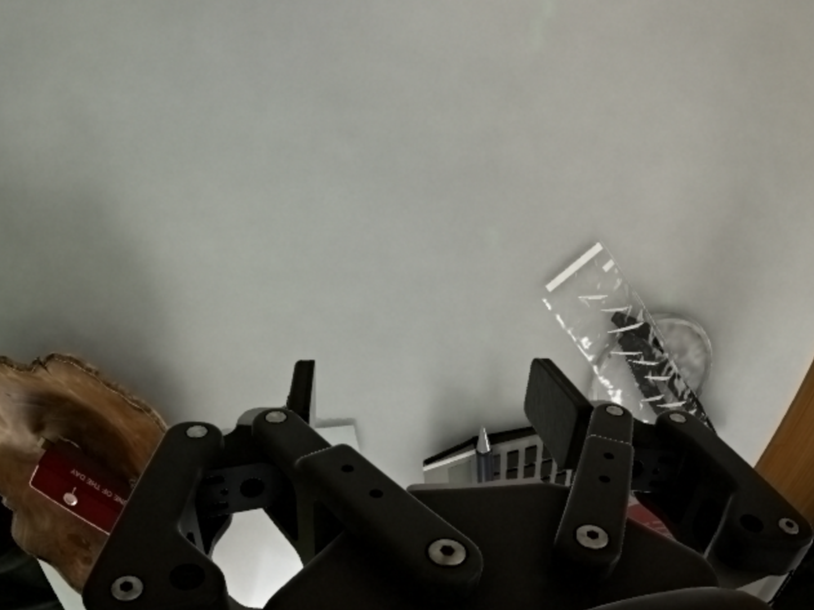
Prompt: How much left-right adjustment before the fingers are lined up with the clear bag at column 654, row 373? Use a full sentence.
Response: The arm's lateral step to align the jaws with the clear bag is 18.6 cm to the right.

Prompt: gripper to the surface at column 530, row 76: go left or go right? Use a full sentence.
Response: Relative to the end effector, the surface at column 530, row 76 falls on the right.

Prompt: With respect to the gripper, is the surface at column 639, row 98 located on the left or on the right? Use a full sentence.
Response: Compared with the jaws, the surface at column 639, row 98 is off to the right.

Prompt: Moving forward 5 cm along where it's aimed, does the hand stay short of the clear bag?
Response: yes

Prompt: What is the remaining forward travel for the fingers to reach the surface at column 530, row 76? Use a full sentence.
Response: Moving straight along its axis, the tool tip reaches the level of the surface at column 530, row 76 after 11.3 cm.

